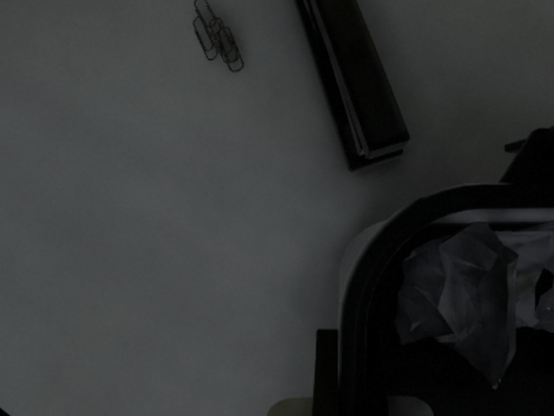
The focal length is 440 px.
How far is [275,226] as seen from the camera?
271mm

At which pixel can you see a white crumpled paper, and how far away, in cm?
[476,279], 21.7 cm

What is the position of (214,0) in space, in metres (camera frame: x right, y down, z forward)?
(-0.047, -0.142, 0.278)

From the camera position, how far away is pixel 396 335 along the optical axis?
259 mm

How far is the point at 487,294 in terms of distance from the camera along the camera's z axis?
18.6 centimetres

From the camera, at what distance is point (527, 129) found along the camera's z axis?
257 millimetres

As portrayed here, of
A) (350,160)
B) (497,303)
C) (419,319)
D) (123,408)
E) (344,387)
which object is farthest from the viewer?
(123,408)

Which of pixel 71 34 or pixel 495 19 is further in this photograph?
pixel 71 34

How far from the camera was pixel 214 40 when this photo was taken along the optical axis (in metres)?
0.27

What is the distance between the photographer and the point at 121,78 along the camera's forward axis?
0.28 metres

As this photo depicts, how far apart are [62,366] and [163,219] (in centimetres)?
13.9

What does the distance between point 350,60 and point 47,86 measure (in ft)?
0.74

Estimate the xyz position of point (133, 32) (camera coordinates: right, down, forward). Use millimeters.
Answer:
(-106, -122, 283)

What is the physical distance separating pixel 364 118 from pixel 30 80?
0.25 metres

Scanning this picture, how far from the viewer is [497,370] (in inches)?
7.42

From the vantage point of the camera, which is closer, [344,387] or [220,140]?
[344,387]

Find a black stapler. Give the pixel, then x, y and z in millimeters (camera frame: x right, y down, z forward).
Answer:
(354, 66), at (40, -74, 216)

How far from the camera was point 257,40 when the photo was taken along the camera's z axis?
27.4 centimetres

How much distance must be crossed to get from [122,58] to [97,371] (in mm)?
219
